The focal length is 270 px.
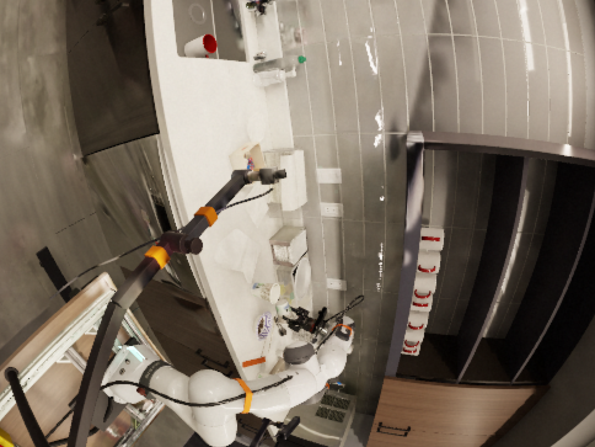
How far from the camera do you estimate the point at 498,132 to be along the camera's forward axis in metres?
0.813

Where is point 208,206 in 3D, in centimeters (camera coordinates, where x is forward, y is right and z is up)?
(45.5, -15.6, 3.0)

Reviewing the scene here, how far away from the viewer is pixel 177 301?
111.3 cm

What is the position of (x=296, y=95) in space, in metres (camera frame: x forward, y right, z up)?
(1.094, -0.001, 0.559)

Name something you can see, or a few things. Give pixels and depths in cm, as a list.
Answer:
- paper towel (290, 163): 106.7 cm
- cup (198, 48): 83.7 cm
- flat napkins (257, 216): 115.5 cm

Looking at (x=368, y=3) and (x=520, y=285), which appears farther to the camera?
(x=520, y=285)

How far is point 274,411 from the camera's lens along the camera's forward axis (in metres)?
0.582

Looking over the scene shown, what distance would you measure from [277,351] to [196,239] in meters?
1.244

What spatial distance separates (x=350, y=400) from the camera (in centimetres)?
169.3

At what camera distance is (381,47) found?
2.842 ft

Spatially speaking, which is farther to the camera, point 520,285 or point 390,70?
point 520,285

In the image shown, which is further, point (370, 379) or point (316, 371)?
point (370, 379)

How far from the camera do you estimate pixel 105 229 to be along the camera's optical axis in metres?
1.152

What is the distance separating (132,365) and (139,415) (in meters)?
0.288

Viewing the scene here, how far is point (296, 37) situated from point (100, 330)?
47.24 inches

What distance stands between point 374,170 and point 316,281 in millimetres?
709

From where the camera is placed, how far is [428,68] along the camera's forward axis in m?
0.831

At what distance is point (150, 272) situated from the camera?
35.6 centimetres
